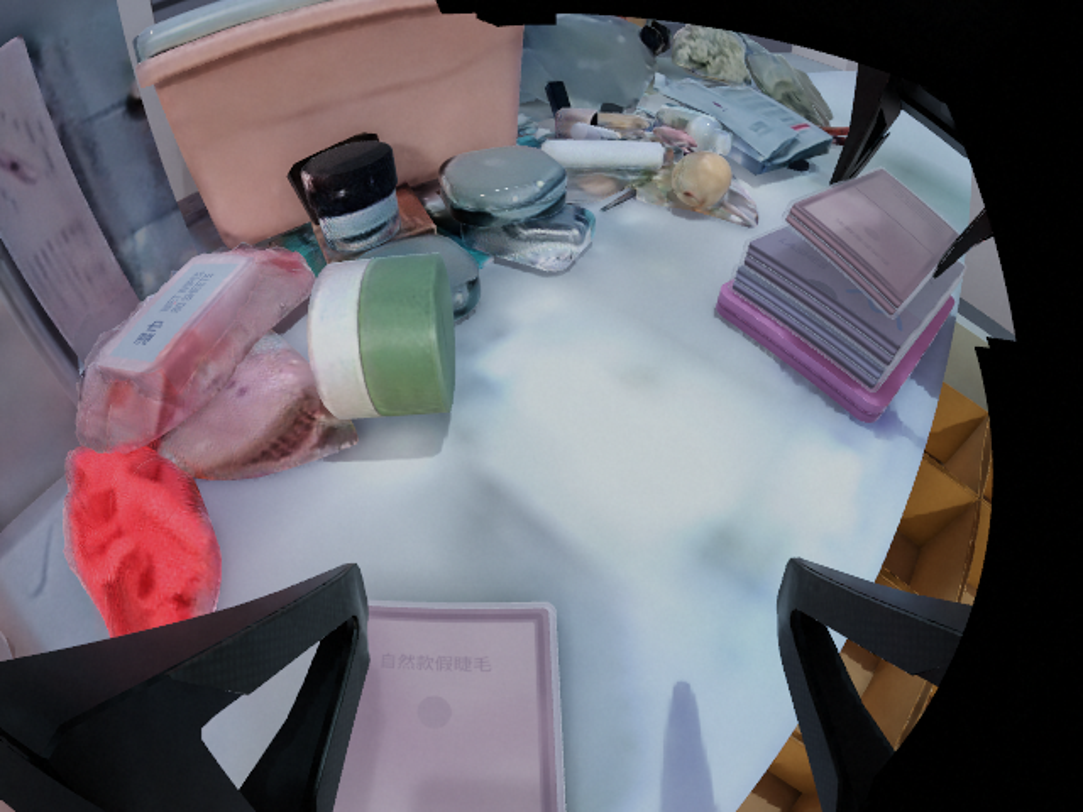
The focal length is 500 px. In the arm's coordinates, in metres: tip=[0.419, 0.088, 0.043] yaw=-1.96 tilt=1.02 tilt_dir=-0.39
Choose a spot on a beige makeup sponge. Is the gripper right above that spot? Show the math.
Beige makeup sponge: pixel (706, 186)
Going straight down, the gripper lands at: (563, 660)
Gap right in the picture ≈ 0.107 m
Gap up in the picture ≈ 0.288 m
Picture right, in the arm's axes = (cos(yaw), sin(yaw)) = (cos(-1.96), sin(-1.96)) = (-0.379, -0.925)
Picture up, in the arm's axes = (-sin(yaw), cos(yaw)) = (0.925, -0.379)
Move = gap right × picture right + gap up × picture up = 0.107 × (-0.379, -0.925) + 0.288 × (0.925, -0.379) = (0.226, -0.208) m
Goal = tip + move = (0.419, 0.088) + (0.226, -0.208) = (0.645, -0.120) m
Length of the move = √(0.226² + (-0.208)²) = 0.307 m
Lined up (within 0.02 m)? 0.307 ≥ 0.02, so no
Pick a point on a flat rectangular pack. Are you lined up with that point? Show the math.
Flat rectangular pack: pixel (863, 366)
Going straight down, the gripper lands at: (563, 660)
Gap right in the picture ≈ 0.144 m
Gap up in the picture ≈ 0.113 m
Picture right, in the arm's axes = (cos(yaw), sin(yaw)) = (cos(-1.96), sin(-1.96)) = (-0.379, -0.925)
Picture up, in the arm's axes = (-sin(yaw), cos(yaw)) = (0.925, -0.379)
Move = gap right × picture right + gap up × picture up = 0.144 × (-0.379, -0.925) + 0.113 × (0.925, -0.379) = (0.050, -0.176) m
Goal = tip + move = (0.419, 0.088) + (0.050, -0.176) = (0.469, -0.088) m
Length of the move = √(0.050² + (-0.176)²) = 0.183 m
Lined up (within 0.02 m)? 0.183 ≥ 0.02, so no
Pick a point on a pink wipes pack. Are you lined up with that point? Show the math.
Pink wipes pack: pixel (214, 323)
Going straight down, the gripper lands at: (563, 660)
Gap right in the picture ≈ -0.171 m
Gap up in the picture ≈ 0.134 m
Picture right, in the arm's axes = (cos(yaw), sin(yaw)) = (cos(-1.96), sin(-1.96)) = (-0.379, -0.925)
Picture up, in the arm's axes = (-sin(yaw), cos(yaw)) = (0.925, -0.379)
Move = gap right × picture right + gap up × picture up = -0.171 × (-0.379, -0.925) + 0.134 × (0.925, -0.379) = (0.189, 0.107) m
Goal = tip + move = (0.419, 0.088) + (0.189, 0.107) = (0.608, 0.195) m
Length of the move = √(0.189² + 0.107²) = 0.217 m
Lined up (within 0.02 m)? 0.217 ≥ 0.02, so no
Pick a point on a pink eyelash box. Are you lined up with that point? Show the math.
Pink eyelash box: pixel (855, 232)
Going straight down, the gripper lands at: (563, 660)
Gap right in the picture ≈ 0.144 m
Gap up in the picture ≈ 0.161 m
Picture right, in the arm's axes = (cos(yaw), sin(yaw)) = (cos(-1.96), sin(-1.96)) = (-0.379, -0.925)
Picture up, in the arm's axes = (-sin(yaw), cos(yaw)) = (0.925, -0.379)
Move = gap right × picture right + gap up × picture up = 0.144 × (-0.379, -0.925) + 0.161 × (0.925, -0.379) = (0.094, -0.194) m
Goal = tip + move = (0.419, 0.088) + (0.094, -0.194) = (0.513, -0.106) m
Length of the move = √(0.094² + (-0.194)²) = 0.216 m
Lined up (within 0.02 m)? 0.216 ≥ 0.02, so no
